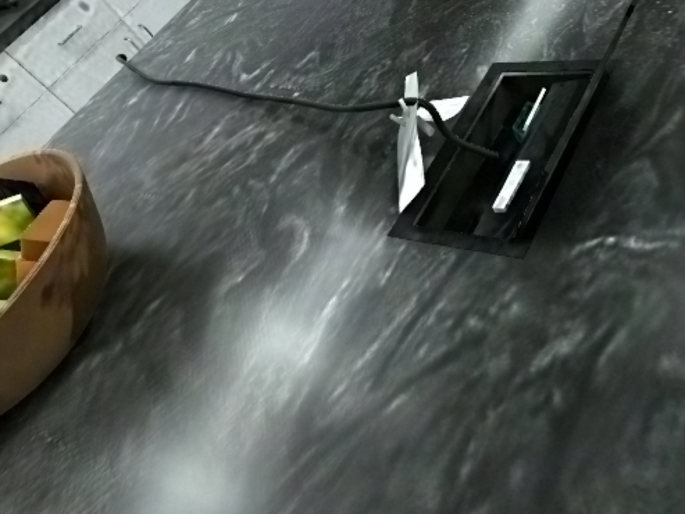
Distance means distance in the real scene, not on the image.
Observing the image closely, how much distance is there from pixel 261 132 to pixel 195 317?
0.834 feet

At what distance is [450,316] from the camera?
384 mm

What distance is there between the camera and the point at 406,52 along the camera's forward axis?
2.133ft

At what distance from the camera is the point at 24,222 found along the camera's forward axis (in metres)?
0.603

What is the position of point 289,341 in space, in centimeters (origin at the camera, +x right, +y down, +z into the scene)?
(-3.5, 6.9, 45.5)

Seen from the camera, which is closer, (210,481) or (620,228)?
(620,228)

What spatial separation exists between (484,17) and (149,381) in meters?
0.497

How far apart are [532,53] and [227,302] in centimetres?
37.1

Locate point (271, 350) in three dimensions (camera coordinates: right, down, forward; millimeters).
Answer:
(-49, 77, 459)

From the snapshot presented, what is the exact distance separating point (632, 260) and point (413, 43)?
0.417m

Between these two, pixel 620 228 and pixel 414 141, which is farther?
pixel 414 141

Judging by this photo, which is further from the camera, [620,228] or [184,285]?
[184,285]

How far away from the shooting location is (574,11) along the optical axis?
1.764 ft

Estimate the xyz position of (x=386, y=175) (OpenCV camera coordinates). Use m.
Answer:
(0.048, -0.073, 0.525)

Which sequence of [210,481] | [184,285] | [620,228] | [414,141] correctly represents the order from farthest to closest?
[184,285] > [414,141] > [210,481] > [620,228]

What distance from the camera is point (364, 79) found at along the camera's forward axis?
657 mm

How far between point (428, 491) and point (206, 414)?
20.6 cm

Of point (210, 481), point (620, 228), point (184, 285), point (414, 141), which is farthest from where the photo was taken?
point (184, 285)

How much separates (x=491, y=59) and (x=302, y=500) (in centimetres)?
44.8

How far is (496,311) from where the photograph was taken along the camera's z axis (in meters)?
0.364

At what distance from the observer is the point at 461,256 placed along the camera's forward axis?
1.357 feet

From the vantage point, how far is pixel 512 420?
1.013 ft

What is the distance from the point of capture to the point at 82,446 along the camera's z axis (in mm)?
505
